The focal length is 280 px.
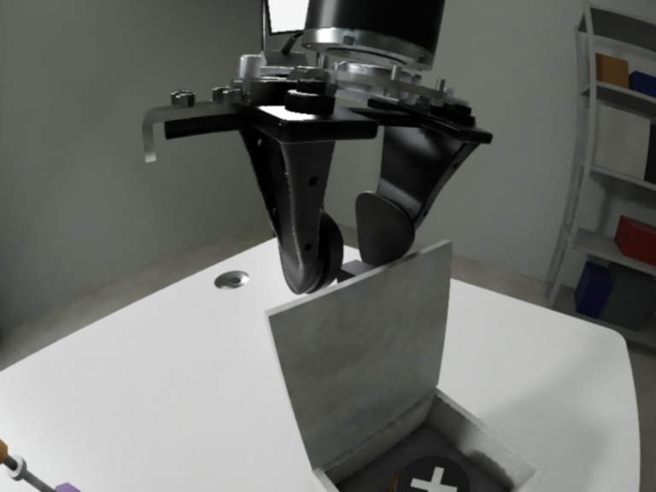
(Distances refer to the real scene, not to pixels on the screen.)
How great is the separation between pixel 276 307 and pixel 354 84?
0.300 feet

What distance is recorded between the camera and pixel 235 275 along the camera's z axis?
52.1 centimetres

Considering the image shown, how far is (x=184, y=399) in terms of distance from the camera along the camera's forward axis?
26.7 cm

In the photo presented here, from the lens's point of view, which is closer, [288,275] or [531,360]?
[288,275]

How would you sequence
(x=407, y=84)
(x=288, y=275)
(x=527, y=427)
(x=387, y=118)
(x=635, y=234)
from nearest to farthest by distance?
(x=407, y=84)
(x=387, y=118)
(x=288, y=275)
(x=527, y=427)
(x=635, y=234)

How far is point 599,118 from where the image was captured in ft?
2.70

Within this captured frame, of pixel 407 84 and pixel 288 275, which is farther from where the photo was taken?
pixel 288 275

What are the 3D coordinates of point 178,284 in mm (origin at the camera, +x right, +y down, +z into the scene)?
(-290, 74, 498)

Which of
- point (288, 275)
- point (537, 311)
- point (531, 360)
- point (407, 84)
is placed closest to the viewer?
point (407, 84)

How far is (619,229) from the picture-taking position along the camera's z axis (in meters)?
1.03

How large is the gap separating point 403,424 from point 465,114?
198mm

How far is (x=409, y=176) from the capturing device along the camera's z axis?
0.14 m

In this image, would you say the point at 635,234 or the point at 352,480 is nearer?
the point at 352,480

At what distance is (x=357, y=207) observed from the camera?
0.16 metres

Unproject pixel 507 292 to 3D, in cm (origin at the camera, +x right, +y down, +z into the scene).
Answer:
(122.1, 31.6, 165.1)

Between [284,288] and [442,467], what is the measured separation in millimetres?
389

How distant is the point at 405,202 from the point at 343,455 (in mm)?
157

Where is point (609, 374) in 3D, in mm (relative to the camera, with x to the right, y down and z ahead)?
(394, 180, 228)

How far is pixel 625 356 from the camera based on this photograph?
0.24 metres

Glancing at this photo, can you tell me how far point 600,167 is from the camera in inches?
34.55

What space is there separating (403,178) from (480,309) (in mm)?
362

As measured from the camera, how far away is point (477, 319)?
0.38 meters

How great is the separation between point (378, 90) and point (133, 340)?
0.45m
